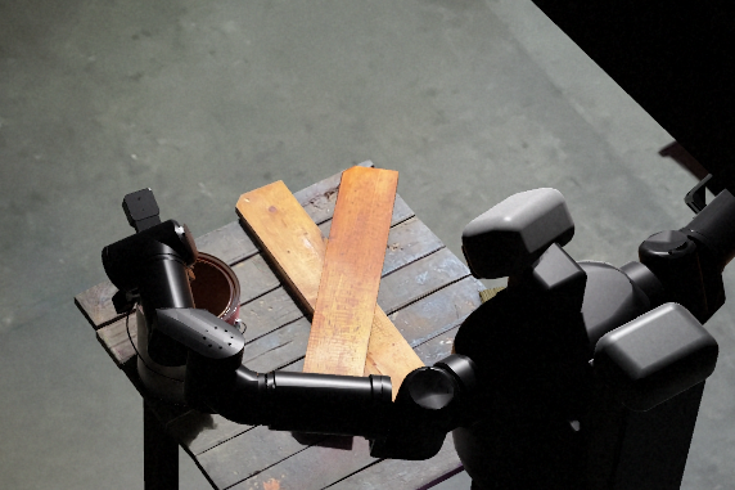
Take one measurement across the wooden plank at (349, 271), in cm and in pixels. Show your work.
Real size ≈ 10.2 cm
Endpoints: (322, 266), (381, 277)
Size in the image = sqrt((381 - 322)^2 + (277 - 266)^2) = 60 px
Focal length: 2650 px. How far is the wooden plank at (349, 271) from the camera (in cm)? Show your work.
Depth = focal length * real size / size in the image = 2650 * 10.2 / 60 = 450.5 cm
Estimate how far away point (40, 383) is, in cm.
539.4
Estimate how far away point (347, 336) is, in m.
4.405
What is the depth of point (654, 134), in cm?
594.3
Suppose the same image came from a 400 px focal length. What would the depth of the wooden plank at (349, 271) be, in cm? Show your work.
Depth = focal length * real size / size in the image = 400 * 10.2 / 60 = 68.0 cm
